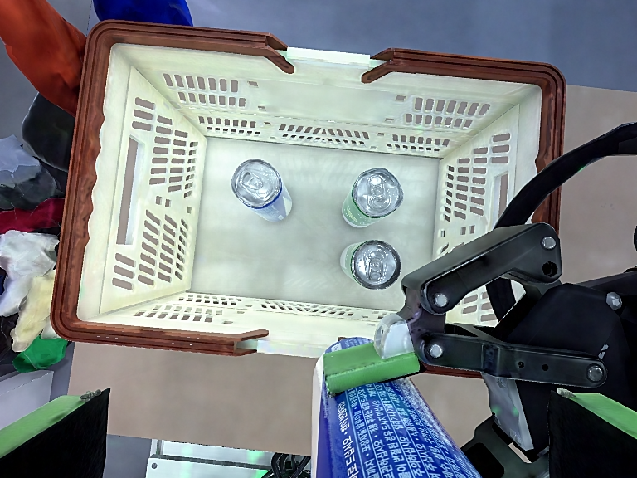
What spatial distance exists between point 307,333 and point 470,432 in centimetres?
35.0

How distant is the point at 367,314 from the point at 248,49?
1.017 feet

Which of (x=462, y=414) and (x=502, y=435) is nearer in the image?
(x=502, y=435)

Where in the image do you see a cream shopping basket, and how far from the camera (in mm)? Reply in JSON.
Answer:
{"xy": [535, 100], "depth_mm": 242}

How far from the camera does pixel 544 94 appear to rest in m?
0.231

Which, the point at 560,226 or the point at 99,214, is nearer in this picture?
the point at 99,214

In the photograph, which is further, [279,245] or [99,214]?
[279,245]

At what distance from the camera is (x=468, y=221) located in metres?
0.333

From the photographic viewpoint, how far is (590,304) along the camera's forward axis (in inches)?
4.36

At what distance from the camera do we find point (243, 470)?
535mm

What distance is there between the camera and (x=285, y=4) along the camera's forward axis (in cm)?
137.5

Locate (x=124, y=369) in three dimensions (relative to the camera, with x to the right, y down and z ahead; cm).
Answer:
(-28.8, 19.4, 41.8)

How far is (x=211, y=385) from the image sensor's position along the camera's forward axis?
41.8 centimetres

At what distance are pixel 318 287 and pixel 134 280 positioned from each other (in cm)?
23.0

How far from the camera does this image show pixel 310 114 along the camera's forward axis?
0.326 metres

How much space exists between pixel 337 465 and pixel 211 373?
405mm

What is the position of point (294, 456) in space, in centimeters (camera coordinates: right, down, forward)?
(-4.4, 40.9, 52.8)

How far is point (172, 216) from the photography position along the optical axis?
1.147ft
